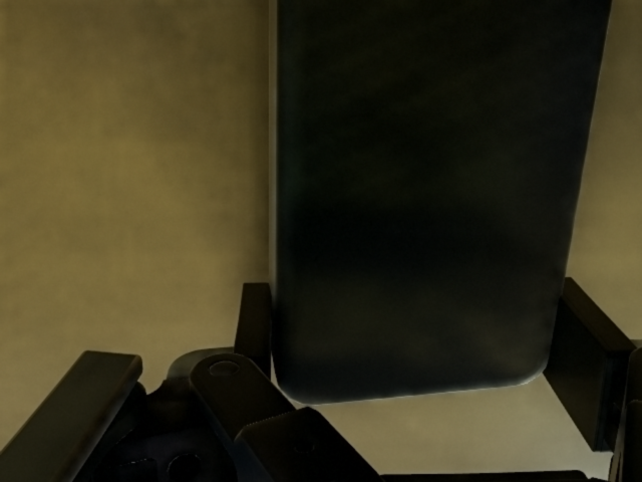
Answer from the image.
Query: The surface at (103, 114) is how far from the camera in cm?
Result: 14.8 cm, roughly.
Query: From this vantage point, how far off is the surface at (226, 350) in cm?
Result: 13.6 cm or so.
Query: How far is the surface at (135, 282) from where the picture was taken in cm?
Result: I'd estimate 16.6 cm.
